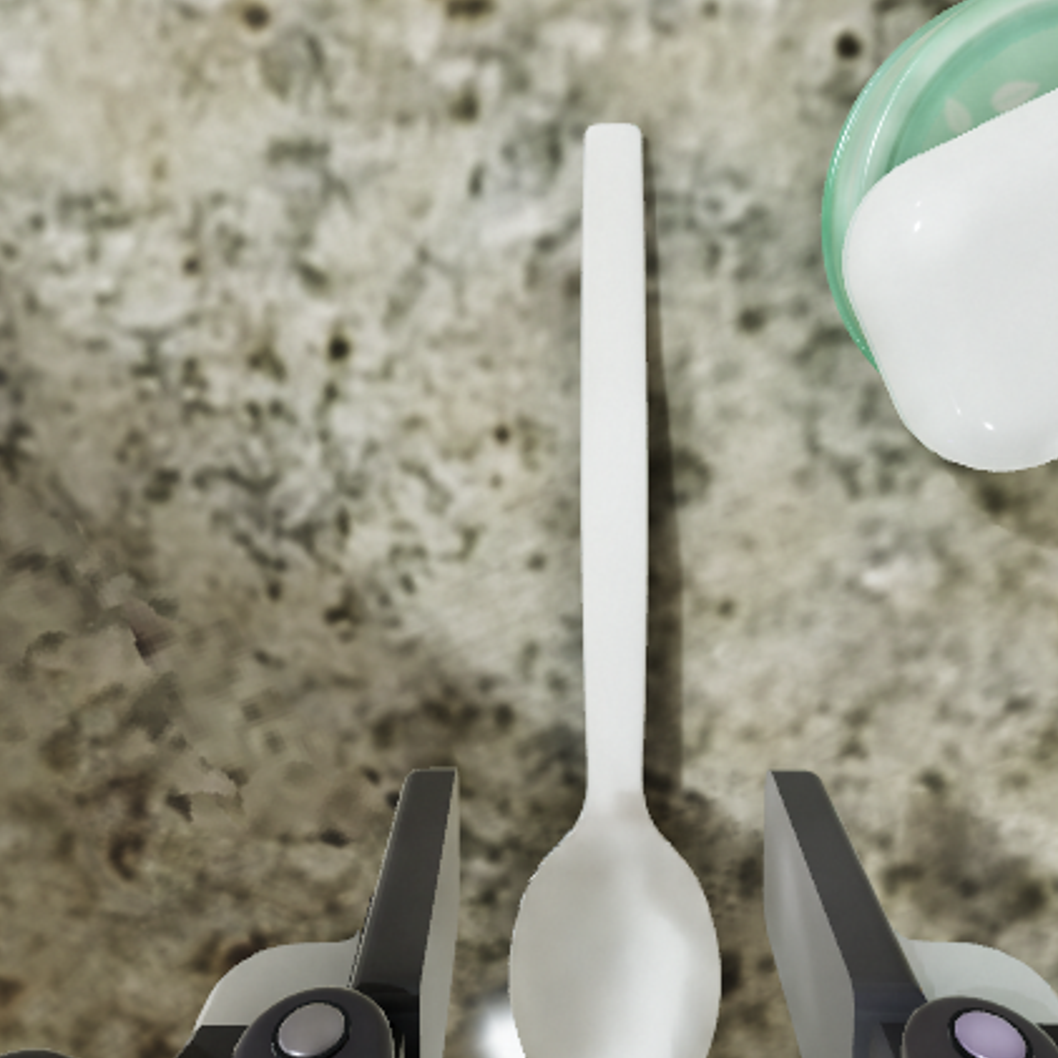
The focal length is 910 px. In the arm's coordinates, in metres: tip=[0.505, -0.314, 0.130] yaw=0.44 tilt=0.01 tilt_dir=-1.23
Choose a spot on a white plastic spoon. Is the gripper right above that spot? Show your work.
White plastic spoon: at (591, 898)
Spot straight below the gripper: (601, 708)
Error right in the picture ≈ -0.001 m
Error up in the picture ≈ -0.040 m
Picture right, in the arm's axes = (cos(yaw), sin(yaw)) = (cos(0.44), sin(0.44)) = (0.905, 0.426)
Picture up, in the arm's axes = (-sin(yaw), cos(yaw)) = (-0.426, 0.905)
Move = error right × picture right + error up × picture up = -0.001 × (0.905, 0.426) + (-0.040) × (-0.426, 0.905) = (0.016, -0.037) m
Target = tip + move = (0.505, -0.314) + (0.016, -0.037) = (0.521, -0.351) m
Length of the move = √(0.016² + (-0.037)²) = 0.040 m
Lined up (within 0.02 m)? 0.040 ≥ 0.02, so no
